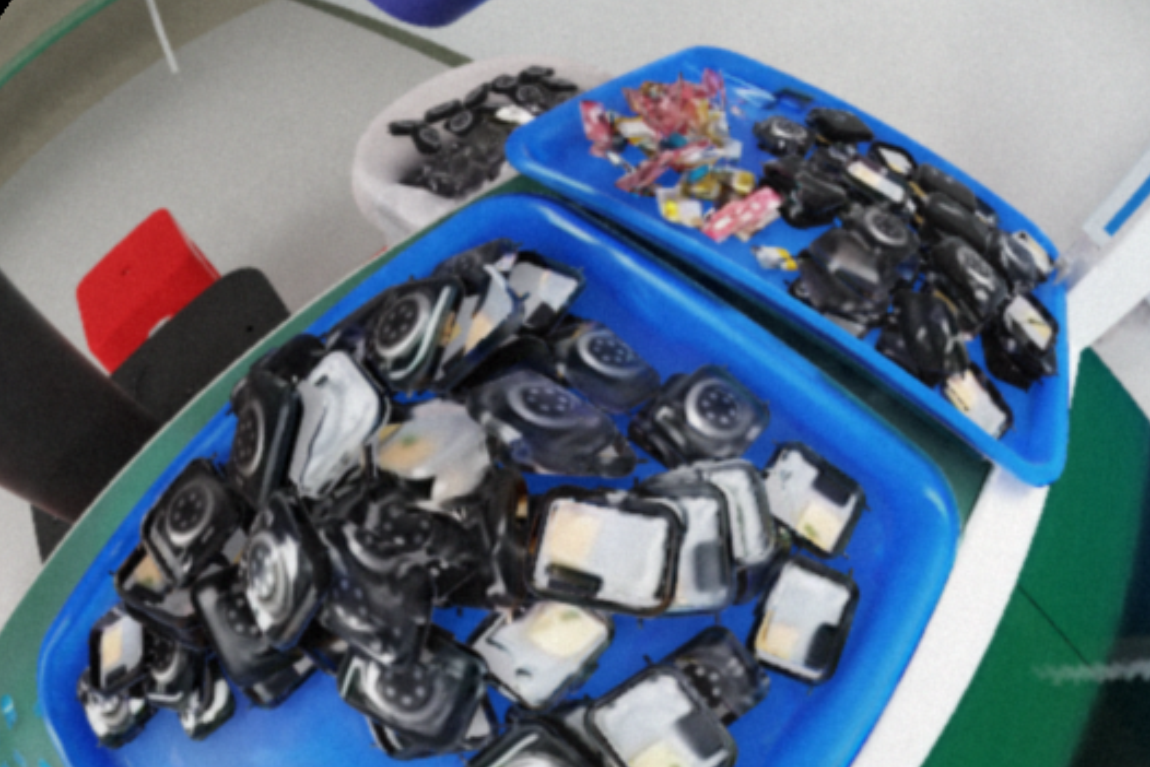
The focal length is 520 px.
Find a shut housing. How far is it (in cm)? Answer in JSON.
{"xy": [405, 331], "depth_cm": 15.4}
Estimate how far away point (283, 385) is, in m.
0.135
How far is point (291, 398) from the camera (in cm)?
13.3
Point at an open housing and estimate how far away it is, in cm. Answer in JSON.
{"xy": [597, 540], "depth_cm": 14.7}
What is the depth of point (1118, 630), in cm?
18.5
